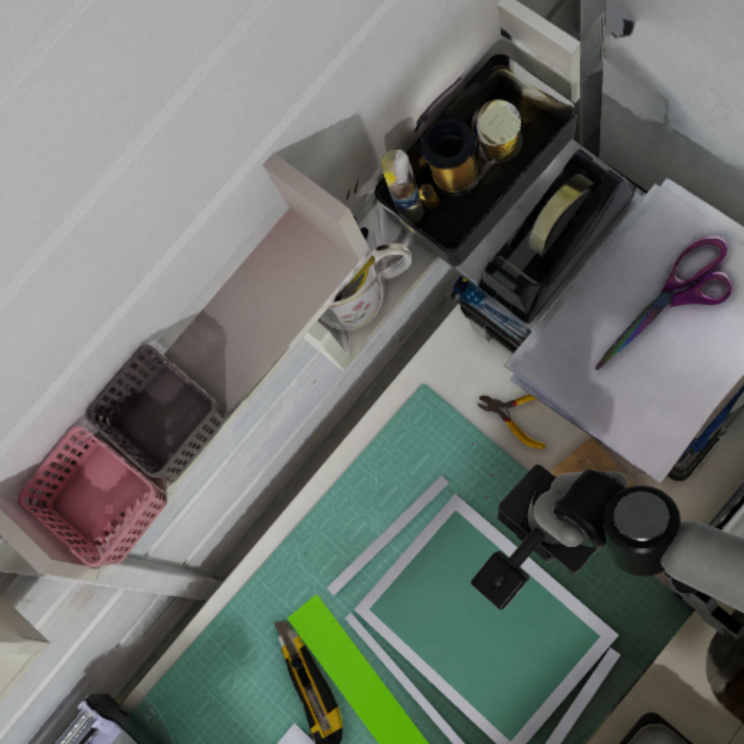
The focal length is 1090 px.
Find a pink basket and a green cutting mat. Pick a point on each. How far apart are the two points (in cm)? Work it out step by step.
Pink basket: pixel (104, 524), depth ≈ 102.8 cm
Green cutting mat: pixel (199, 704), depth ≈ 141.7 cm
Difference across the image ≈ 28.4 cm
Depth difference = 141.7 - 102.8 = 38.9 cm
Straight-line distance = √(difference across the image² + depth difference²) = √(28.4² + 38.9²) = 48.2 cm
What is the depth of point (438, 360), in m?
1.468
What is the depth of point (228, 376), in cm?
104.3
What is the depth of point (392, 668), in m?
1.379
